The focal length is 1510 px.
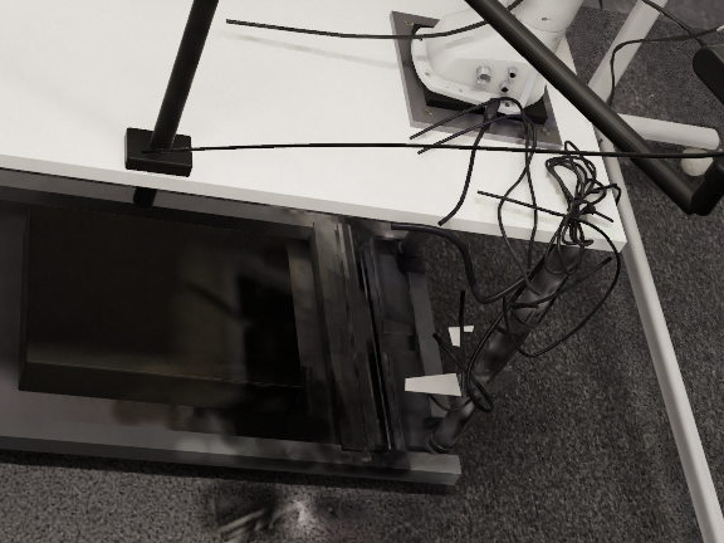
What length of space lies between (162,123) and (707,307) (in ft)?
5.76

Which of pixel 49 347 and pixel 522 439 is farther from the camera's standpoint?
pixel 522 439

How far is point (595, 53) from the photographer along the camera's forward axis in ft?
12.67

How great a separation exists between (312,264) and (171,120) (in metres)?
1.04

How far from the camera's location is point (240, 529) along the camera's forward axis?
2638 millimetres

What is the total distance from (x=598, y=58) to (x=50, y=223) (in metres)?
1.68

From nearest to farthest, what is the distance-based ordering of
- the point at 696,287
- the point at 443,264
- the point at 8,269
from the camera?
1. the point at 8,269
2. the point at 443,264
3. the point at 696,287

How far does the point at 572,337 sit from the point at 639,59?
3.368ft

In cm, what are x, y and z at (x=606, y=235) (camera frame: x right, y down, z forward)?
(36.5, -5.3, 225.4)

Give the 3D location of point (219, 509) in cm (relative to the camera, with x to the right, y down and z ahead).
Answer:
(-25.0, 41.8, 265.0)

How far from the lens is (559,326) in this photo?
3203 millimetres

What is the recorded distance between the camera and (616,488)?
297.0 centimetres

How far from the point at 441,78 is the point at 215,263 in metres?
0.69

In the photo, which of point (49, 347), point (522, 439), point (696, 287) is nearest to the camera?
point (49, 347)

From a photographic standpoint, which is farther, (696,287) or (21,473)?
(696,287)

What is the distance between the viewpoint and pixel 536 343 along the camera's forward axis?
3148 millimetres

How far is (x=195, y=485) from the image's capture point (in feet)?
8.74

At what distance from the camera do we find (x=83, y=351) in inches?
101.86

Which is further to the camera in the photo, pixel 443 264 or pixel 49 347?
pixel 443 264

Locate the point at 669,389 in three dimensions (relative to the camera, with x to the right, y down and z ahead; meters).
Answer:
(0.606, 0.232, 2.977)

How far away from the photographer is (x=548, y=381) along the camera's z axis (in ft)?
10.15

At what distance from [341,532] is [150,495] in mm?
348

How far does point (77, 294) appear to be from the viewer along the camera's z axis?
8.729 ft
